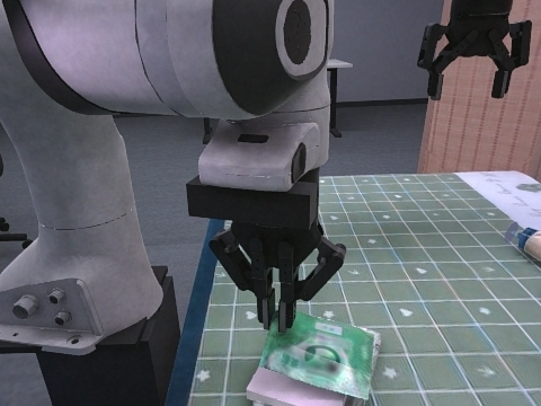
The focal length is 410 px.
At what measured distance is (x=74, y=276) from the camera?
0.454 m

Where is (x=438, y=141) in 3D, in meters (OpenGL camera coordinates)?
(0.645, 0.235, -1.582)

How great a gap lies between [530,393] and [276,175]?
0.354 metres

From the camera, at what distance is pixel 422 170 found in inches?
66.35

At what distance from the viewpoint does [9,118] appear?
1.221 feet

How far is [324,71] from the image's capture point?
30.6cm

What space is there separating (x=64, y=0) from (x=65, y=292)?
0.346 metres

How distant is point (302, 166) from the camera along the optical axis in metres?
0.291

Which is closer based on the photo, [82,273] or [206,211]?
[206,211]

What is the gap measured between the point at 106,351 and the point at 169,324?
0.111m

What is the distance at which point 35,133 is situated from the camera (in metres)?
0.385

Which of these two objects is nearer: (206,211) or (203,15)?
(203,15)

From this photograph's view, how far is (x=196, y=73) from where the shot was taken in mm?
201

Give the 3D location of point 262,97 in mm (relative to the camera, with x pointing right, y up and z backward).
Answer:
(-5, 55, -216)

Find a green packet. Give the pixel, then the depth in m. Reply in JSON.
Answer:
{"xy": [306, 354], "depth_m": 0.399}

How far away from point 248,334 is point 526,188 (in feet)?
2.392

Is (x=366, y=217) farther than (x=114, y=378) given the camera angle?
Yes

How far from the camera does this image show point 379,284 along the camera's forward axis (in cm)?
58.0
